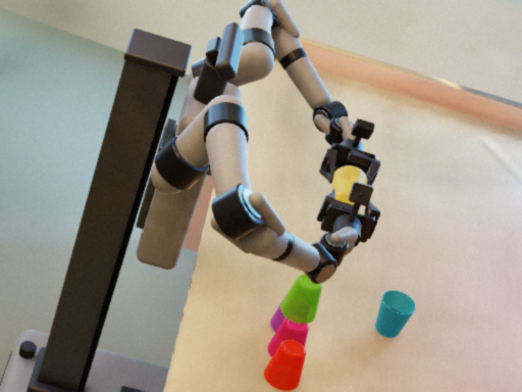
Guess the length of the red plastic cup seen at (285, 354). 0.10 m
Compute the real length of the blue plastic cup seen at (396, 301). 0.11 m
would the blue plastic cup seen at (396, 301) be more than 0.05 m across yes
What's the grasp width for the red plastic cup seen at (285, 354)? 0.07 m
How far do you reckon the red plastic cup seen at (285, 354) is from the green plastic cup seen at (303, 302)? 0.12 m
